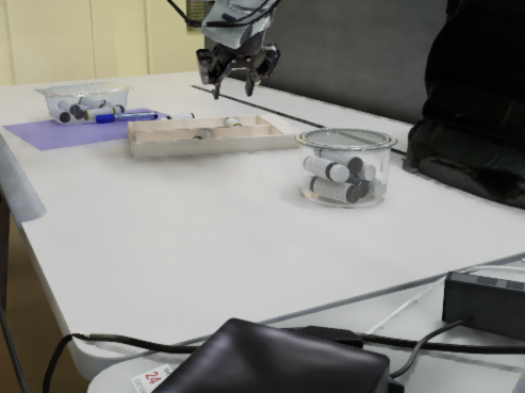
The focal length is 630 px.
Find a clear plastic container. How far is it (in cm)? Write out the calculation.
Pixel: (59, 98)
Opposite edges: (47, 106), (126, 99)
Span in the image = √((126 - 47)² + (106 - 99)²) = 79 px
Physical span ≈ 16.5 cm
Distance from the camera = focal length · physical span / span in the image = 630 · 16.5 / 79 = 131.6 cm
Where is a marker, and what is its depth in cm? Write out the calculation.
Pixel: (125, 117)
Opposite edges: (112, 117), (157, 114)
Span in the image = √((157 - 112)² + (117 - 114)²) = 45 px
Physical span ≈ 9.3 cm
Distance from the camera = focal length · physical span / span in the image = 630 · 9.3 / 45 = 130.2 cm
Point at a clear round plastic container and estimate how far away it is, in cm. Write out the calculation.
Pixel: (324, 173)
Opposite edges: (301, 170), (388, 172)
Span in the image = √((388 - 301)² + (172 - 170)²) = 87 px
Physical span ≈ 10.7 cm
Distance from the camera = focal length · physical span / span in the image = 630 · 10.7 / 87 = 77.5 cm
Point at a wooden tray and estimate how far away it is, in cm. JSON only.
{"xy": [160, 131], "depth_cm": 110.0}
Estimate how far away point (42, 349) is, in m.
1.792
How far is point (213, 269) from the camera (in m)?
0.607
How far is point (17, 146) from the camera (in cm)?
112.6
